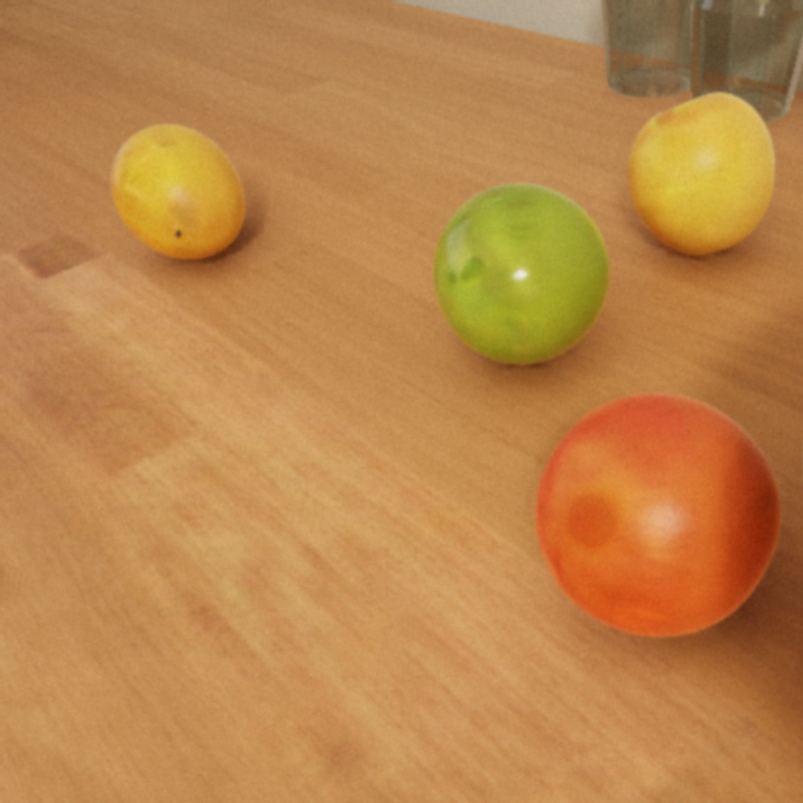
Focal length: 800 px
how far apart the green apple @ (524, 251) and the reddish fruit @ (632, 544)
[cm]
roughly 16 centimetres
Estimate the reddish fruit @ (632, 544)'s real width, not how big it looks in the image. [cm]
roughly 7 centimetres
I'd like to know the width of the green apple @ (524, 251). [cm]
roughly 8 centimetres
